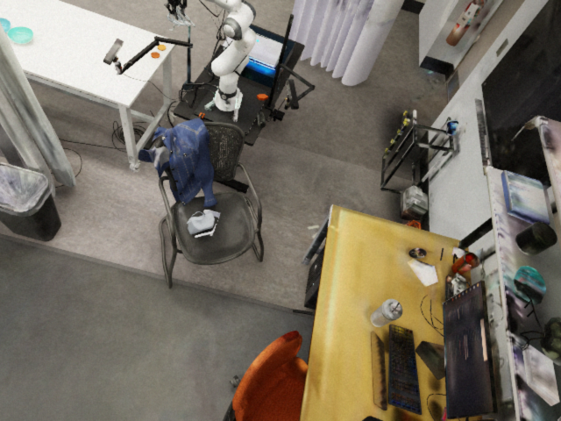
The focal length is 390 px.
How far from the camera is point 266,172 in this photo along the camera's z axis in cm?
341.3

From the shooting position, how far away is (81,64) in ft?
8.553

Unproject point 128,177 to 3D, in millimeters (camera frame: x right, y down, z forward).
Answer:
(-1206, -260, 3114)

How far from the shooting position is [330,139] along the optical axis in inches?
148.32

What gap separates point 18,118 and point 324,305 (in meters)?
2.029

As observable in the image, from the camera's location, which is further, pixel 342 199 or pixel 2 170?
pixel 342 199

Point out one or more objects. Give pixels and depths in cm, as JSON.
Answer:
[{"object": "clear bottle", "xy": [379, 318], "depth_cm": 198.4}, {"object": "vr headset", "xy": [202, 221], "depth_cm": 242.0}, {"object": "teal bowl", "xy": [25, 37], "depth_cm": 263.5}, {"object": "blue denim jacket", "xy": [188, 161], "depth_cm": 225.9}, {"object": "black mesh chair", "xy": [242, 235], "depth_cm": 253.3}, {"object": "waste bin", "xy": [18, 201], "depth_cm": 251.6}]

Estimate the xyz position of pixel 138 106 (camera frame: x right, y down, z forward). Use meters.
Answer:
(-1.265, -0.928, 3.511)

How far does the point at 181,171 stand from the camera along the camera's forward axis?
2.296 meters

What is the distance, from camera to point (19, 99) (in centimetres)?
213.9

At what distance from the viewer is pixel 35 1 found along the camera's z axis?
2857mm

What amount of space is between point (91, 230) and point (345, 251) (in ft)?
5.991

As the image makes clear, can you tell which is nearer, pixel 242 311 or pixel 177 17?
pixel 177 17

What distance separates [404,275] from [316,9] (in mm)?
2716

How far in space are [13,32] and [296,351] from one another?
2.728 metres

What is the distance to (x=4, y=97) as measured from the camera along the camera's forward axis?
6.907 ft

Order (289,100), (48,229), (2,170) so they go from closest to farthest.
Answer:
1. (289,100)
2. (2,170)
3. (48,229)

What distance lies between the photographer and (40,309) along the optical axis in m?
2.493
